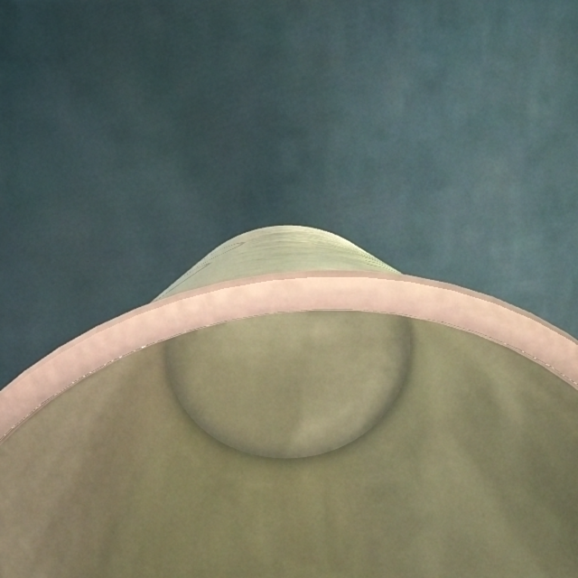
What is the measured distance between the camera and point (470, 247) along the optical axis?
232 mm

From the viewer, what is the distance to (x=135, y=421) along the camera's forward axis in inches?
3.93

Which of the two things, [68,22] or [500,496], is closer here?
[500,496]

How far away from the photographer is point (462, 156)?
219 mm

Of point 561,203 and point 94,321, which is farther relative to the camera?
point 561,203

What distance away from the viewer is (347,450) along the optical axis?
12.5 centimetres

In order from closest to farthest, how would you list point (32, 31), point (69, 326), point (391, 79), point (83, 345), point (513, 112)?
point (83, 345) → point (32, 31) → point (69, 326) → point (391, 79) → point (513, 112)

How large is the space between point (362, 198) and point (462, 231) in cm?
5.1

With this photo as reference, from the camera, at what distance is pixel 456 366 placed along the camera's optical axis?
9.4 cm

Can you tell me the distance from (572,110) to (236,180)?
0.499 feet

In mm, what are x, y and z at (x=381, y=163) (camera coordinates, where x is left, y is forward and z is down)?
(-34, 205, -47)

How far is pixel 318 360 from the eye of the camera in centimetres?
12.0

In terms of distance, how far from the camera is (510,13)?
211mm

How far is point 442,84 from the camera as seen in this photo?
207 millimetres

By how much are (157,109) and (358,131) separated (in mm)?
71

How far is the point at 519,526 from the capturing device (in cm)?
7.6

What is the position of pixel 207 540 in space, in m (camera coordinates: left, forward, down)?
(0.015, 0.100, 0.046)

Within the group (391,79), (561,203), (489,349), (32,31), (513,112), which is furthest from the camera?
(561,203)

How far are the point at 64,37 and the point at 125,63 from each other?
17 mm

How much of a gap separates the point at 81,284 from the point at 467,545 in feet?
0.438

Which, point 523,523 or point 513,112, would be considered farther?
point 513,112

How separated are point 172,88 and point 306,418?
0.108 m

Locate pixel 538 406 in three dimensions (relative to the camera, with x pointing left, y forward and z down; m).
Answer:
(-0.029, 0.065, 0.014)
